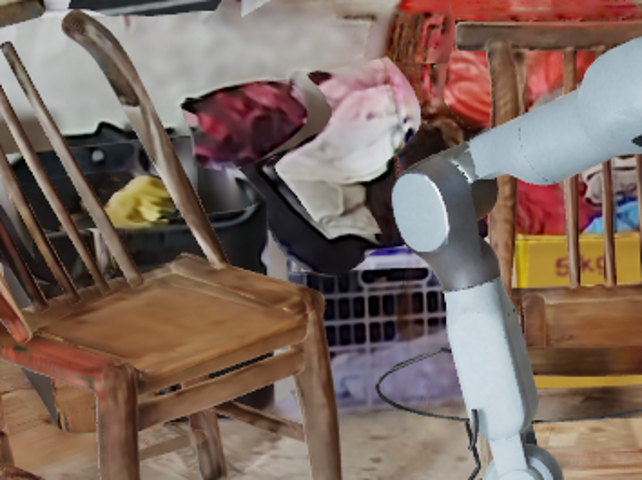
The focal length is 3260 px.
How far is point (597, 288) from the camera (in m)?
4.238
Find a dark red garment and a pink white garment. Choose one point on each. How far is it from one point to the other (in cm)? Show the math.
Dark red garment: at (274, 107), depth: about 489.6 cm
Pink white garment: at (365, 118), depth: about 472.2 cm
Difference across the image: about 15.5 cm
Depth difference = 489.6 - 472.2 = 17.4 cm
Distance = sqrt(difference across the image^2 + depth difference^2) = sqrt(15.5^2 + 17.4^2) = 23.3 cm
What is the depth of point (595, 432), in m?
4.609
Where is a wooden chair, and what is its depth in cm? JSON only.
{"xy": [138, 341], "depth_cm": 410.1}
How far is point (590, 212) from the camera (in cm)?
455.3
